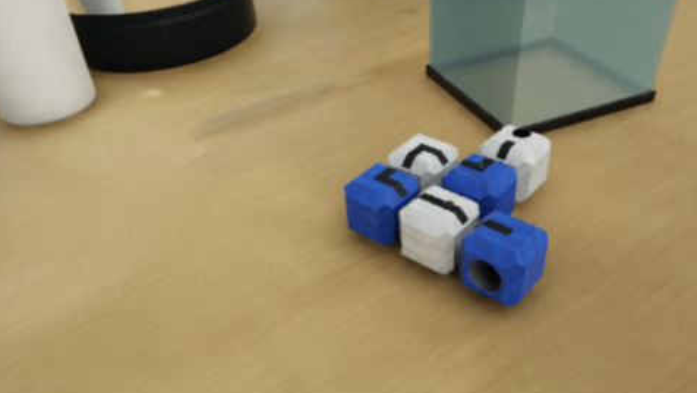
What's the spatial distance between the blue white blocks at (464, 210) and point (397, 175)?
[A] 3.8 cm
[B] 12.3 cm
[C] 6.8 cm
[A]
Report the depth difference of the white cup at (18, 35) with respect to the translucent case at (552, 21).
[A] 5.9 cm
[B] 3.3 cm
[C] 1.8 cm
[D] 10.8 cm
[A]
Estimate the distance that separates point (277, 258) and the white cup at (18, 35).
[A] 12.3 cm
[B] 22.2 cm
[B]
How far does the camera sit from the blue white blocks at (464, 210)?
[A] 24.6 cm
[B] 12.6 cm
[A]
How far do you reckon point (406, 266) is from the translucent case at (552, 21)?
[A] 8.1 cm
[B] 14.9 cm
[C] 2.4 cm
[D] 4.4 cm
[B]
